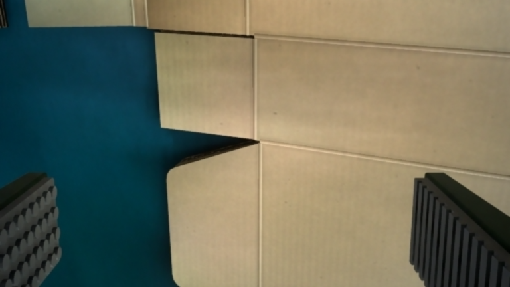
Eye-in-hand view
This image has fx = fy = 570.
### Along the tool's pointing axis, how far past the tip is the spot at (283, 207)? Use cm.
The forward distance from the fingertips along the gripper's pointing direction to the spot at (283, 207) is 12.6 cm.

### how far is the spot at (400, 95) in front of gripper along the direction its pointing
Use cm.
The spot at (400, 95) lies ahead of the gripper tips, along the gripper axis, by 9.6 cm.

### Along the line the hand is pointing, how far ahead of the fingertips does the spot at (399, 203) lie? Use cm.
The spot at (399, 203) lies ahead of the gripper tips, along the gripper axis, by 10.3 cm.

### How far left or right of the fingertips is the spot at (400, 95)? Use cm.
The side-to-side move that centers the gripper on the spot at (400, 95) is 6.7 cm to the right.

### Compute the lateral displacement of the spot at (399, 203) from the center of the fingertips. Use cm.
To line the gripper up with the spot at (399, 203), it needs to move 7.1 cm to the right.

